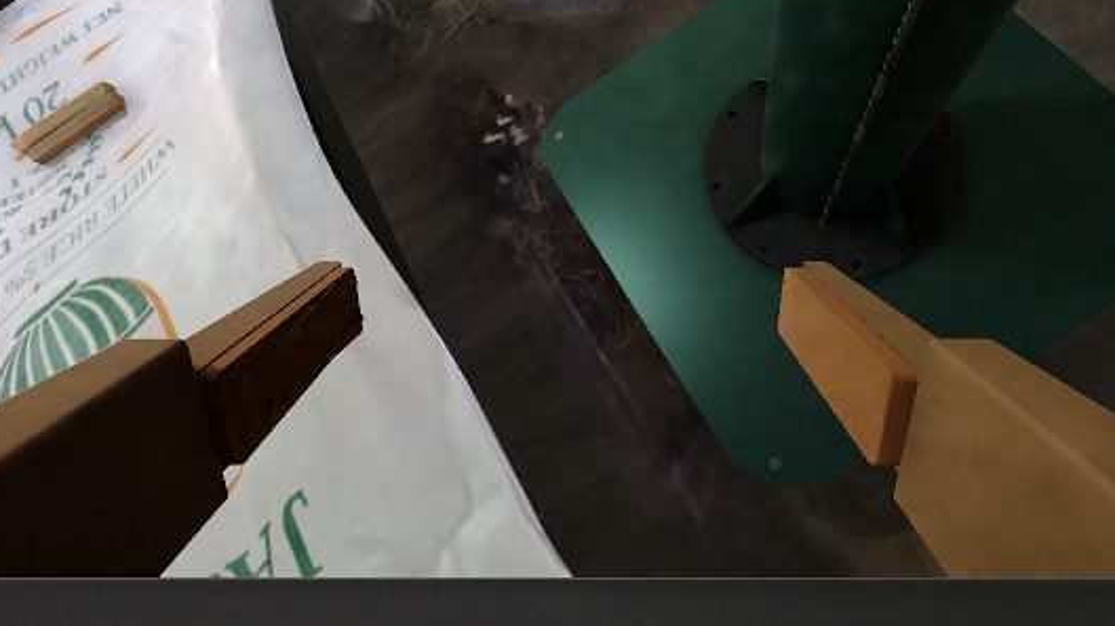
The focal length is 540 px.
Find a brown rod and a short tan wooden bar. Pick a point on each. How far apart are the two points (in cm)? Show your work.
Brown rod: pixel (93, 121), depth ≈ 35.7 cm
Short tan wooden bar: pixel (100, 89), depth ≈ 36.0 cm
Offset in the image plane ≈ 2.2 cm
Depth offset = 36.0 - 35.7 = 0.3 cm
Total distance = √(offset in the image plane² + depth offset²) = √(2.2² + 0.3²) = 2.2 cm
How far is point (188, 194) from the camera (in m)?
0.295
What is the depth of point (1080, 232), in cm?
49.1
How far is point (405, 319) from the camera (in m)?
0.238
